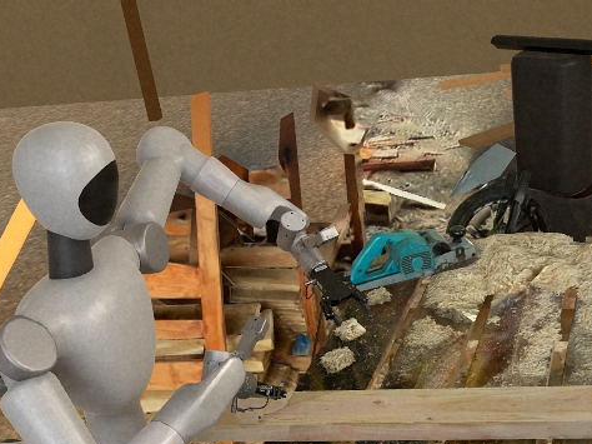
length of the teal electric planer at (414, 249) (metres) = 0.3
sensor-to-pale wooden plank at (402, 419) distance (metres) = 1.9
